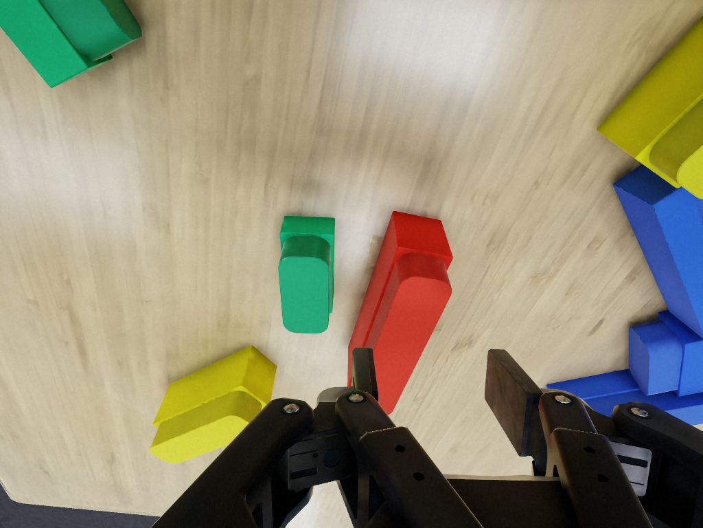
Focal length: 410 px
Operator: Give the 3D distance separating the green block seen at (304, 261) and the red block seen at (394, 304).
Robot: 53 mm
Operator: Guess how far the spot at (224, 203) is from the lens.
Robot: 243 mm
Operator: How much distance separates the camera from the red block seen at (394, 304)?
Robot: 213 mm
